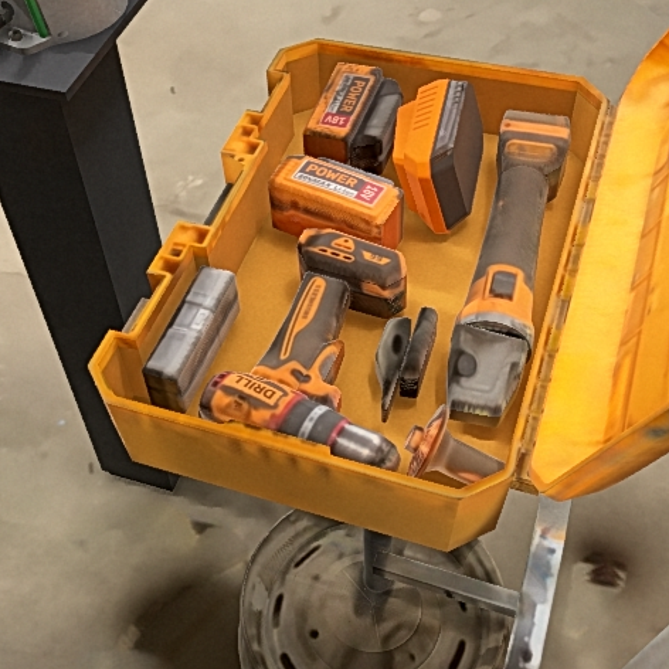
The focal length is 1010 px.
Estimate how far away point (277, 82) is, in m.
1.026
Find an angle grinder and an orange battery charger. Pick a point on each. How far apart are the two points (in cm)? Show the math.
Angle grinder: pixel (478, 398), depth: about 78.8 cm
Orange battery charger: pixel (420, 153), depth: about 90.8 cm
Gap across the image: about 21.5 cm
Depth gap = 90.8 - 78.8 = 12.0 cm
Straight-line distance = sqrt(gap across the image^2 + depth gap^2) = sqrt(21.5^2 + 12.0^2) = 24.6 cm
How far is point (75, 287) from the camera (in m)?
1.359
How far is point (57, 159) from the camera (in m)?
1.175
